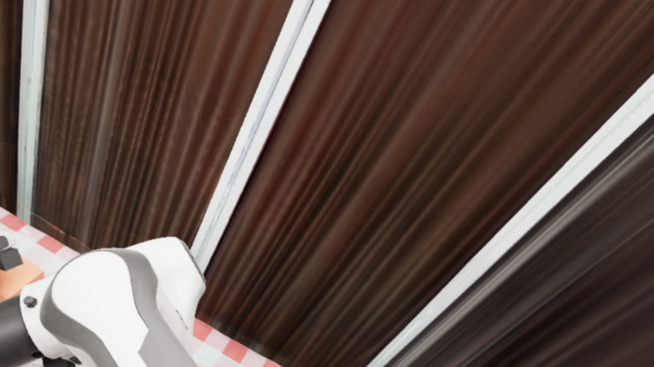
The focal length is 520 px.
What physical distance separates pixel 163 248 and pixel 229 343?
0.486 m

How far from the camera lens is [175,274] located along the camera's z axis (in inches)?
23.42

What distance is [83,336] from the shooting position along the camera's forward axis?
0.446 m

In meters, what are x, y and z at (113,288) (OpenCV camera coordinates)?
(-0.185, 0.091, 0.465)

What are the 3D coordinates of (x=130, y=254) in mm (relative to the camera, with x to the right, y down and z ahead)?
(-183, 67, 502)

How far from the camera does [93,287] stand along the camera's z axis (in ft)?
1.521

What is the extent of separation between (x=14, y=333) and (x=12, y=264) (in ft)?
0.921

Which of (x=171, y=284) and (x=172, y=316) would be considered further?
(x=171, y=284)

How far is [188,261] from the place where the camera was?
60.3 cm

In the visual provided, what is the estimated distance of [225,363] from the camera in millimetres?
997

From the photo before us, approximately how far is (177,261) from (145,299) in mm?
133

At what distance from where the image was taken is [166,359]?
0.428m

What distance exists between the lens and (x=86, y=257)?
1.602 feet

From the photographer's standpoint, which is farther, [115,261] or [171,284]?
[171,284]

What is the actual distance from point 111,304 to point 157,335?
0.050 metres

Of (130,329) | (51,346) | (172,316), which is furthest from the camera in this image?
(51,346)

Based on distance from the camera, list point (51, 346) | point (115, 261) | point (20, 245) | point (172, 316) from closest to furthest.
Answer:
point (115, 261)
point (172, 316)
point (51, 346)
point (20, 245)

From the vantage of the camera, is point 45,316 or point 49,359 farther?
point 49,359

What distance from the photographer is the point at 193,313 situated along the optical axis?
59.5cm

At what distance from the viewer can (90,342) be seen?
442mm

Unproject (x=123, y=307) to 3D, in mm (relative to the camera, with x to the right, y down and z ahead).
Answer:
(-173, 106, 457)

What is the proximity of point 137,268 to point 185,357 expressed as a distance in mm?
103

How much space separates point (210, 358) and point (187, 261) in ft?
1.520
